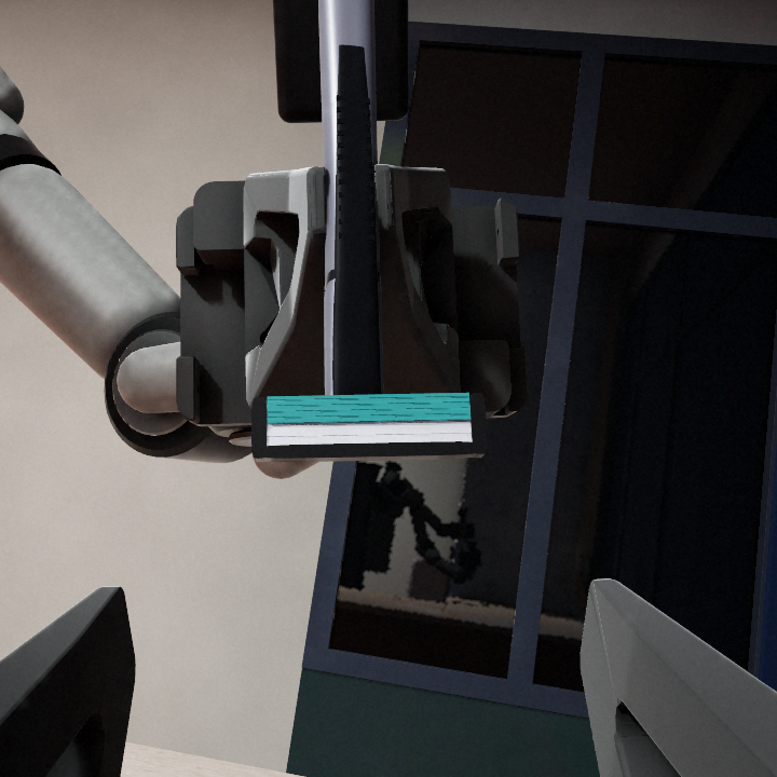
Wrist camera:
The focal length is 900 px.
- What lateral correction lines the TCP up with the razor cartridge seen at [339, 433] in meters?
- It comes to 0.003 m left.
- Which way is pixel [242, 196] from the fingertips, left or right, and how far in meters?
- My estimate is 0.031 m left.
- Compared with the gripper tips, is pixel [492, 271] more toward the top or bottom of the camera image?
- Pixel [492, 271] is closer to the top edge than the gripper tips.
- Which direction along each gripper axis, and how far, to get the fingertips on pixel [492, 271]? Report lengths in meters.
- The gripper should go 0.043 m right, 0.017 m down and 0.173 m forward.
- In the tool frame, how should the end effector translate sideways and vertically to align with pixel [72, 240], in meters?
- Aligning the claw with pixel [72, 240] in the gripper's frame takes 0.130 m left and 0.056 m down.
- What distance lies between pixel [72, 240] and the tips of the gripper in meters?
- Around 0.353 m, I'd say.
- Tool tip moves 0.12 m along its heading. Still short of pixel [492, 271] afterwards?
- yep
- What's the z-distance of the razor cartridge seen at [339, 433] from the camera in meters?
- 0.155 m from the camera.
